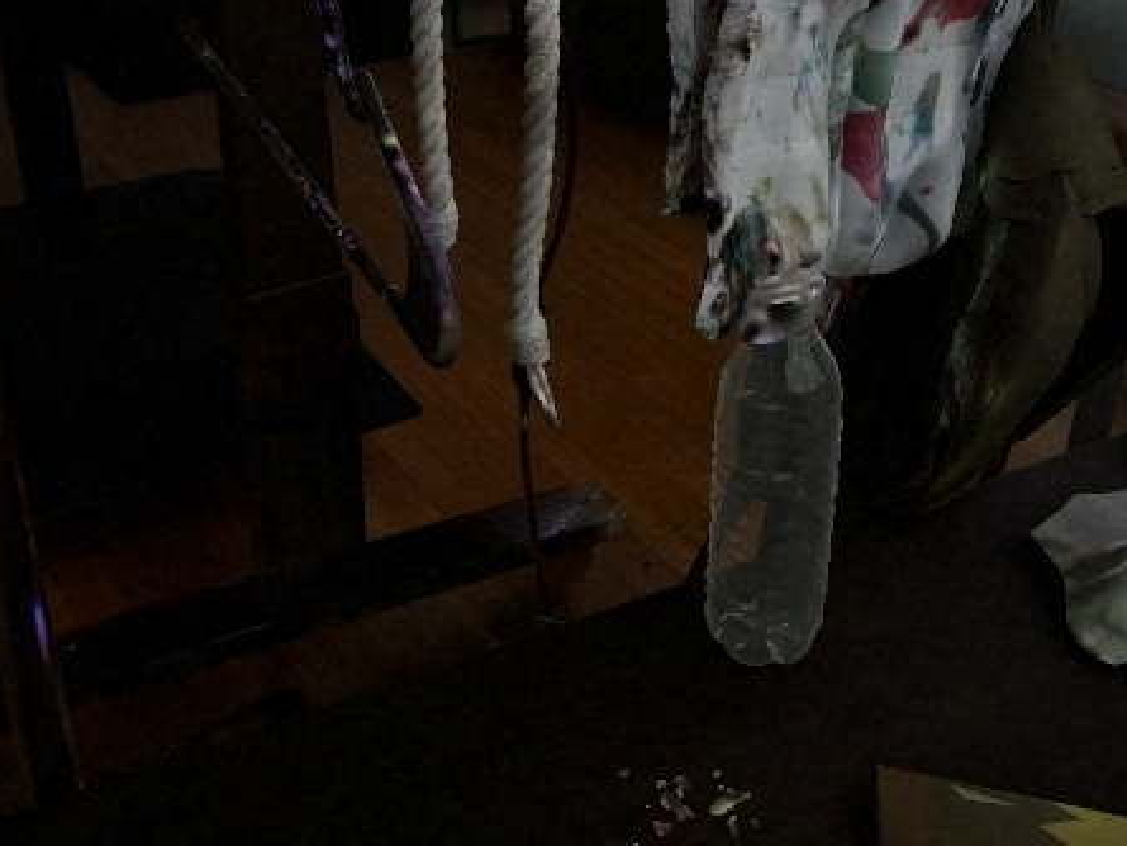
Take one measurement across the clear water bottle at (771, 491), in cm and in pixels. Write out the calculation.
Actual size ≈ 5.8 cm
Opposite edges: (712, 488), (835, 496)
Apparent size = √((835 - 712)² + (496 - 488)²) = 123 px
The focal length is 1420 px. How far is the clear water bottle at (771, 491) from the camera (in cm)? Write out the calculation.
Distance = focal length · actual size / apparent size = 1420 · 5.8 / 123 = 67.0 cm
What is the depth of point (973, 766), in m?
0.65
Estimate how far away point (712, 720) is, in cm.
68.2
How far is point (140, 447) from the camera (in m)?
1.52
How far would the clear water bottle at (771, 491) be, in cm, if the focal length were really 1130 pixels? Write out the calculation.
Distance = focal length · actual size / apparent size = 1130 · 5.8 / 123 = 53.3 cm
